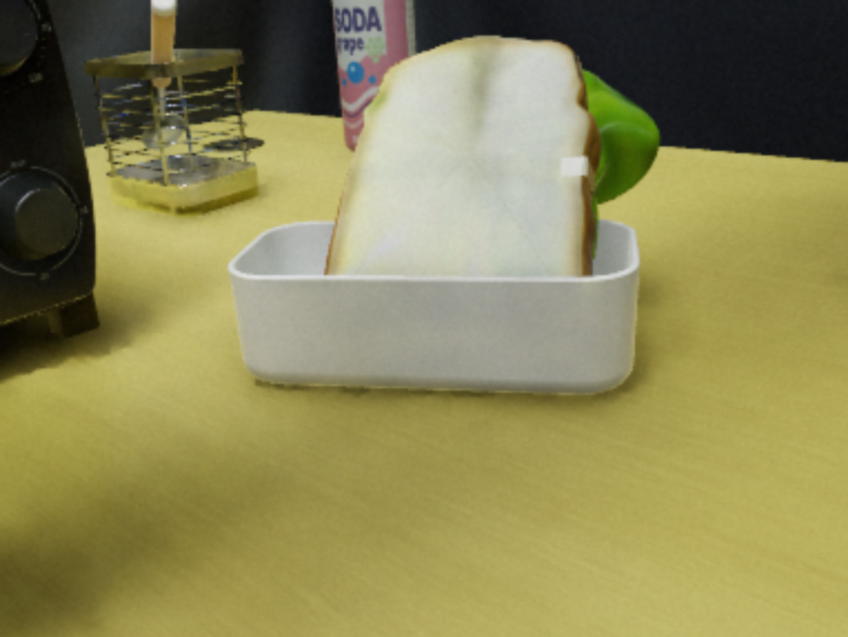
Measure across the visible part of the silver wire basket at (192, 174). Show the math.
Physical span ≈ 9.9 cm
Edge pixels: (163, 64), (183, 216)
Span in the image = sqrt((183 - 163)^2 + (216 - 64)^2) = 153 px
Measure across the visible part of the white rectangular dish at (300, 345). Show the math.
Physical span ≈ 14.9 cm
Edge pixels: (235, 307), (637, 307)
Span in the image = 637 - 235 = 402 px
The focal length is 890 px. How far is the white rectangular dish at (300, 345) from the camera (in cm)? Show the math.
Depth = focal length * physical span / span in the image = 890 * 14.9 / 402 = 33.0 cm
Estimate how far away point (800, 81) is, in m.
1.04
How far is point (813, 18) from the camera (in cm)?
99.5
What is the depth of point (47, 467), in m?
0.31
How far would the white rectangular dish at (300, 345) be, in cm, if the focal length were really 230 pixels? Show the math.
Depth = focal length * physical span / span in the image = 230 * 14.9 / 402 = 8.5 cm
